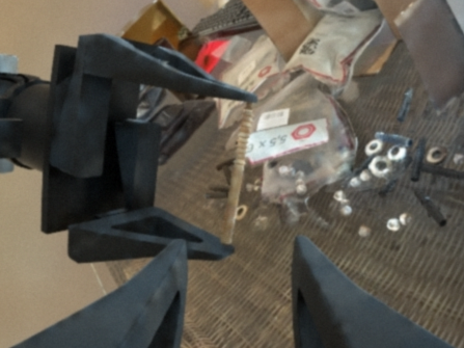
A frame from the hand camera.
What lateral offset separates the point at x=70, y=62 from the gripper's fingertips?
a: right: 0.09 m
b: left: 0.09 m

b

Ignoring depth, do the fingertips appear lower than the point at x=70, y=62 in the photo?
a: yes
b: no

a

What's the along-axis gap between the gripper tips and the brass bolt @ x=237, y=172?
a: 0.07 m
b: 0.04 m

a

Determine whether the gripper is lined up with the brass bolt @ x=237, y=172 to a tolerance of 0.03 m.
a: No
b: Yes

b

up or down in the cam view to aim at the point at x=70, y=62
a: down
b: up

b

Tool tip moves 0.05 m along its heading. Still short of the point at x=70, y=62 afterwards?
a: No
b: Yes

b

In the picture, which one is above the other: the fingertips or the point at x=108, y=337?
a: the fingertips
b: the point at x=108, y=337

a

